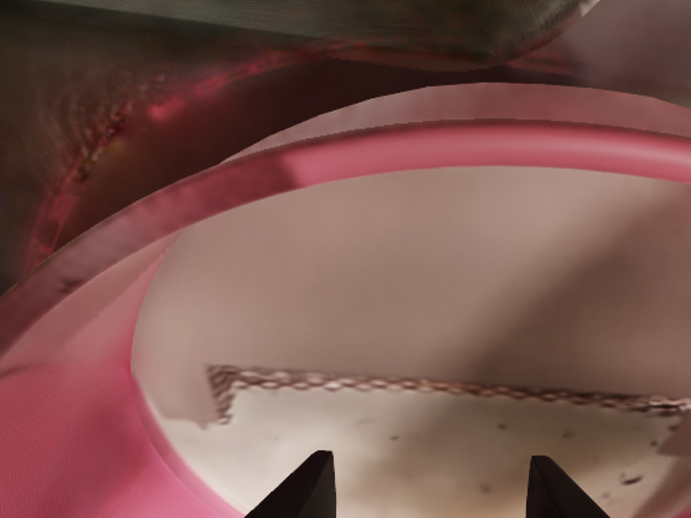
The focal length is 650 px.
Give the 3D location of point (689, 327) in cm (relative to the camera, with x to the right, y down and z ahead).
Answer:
(12.9, 2.6, 23.0)

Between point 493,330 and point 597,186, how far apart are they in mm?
69

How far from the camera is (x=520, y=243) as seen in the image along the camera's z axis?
219 millimetres

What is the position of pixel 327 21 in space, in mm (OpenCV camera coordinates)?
(-6, -93, 261)

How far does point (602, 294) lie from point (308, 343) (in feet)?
0.371

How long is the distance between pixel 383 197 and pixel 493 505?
6.93 inches

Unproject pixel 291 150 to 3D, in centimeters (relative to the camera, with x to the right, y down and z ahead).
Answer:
(-0.9, -1.9, 11.7)

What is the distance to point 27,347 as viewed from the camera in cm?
16.0

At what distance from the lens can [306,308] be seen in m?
0.246

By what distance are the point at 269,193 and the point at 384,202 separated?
99 mm

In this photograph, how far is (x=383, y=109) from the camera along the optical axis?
156 mm

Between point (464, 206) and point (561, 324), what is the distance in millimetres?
64

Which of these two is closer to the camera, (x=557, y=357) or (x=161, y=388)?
(x=557, y=357)

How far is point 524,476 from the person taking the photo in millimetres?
289

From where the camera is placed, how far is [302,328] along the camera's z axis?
0.252 m

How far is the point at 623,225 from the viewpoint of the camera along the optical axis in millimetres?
209

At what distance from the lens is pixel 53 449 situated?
232mm

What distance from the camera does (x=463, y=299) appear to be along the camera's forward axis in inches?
9.26

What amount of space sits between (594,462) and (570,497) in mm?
218
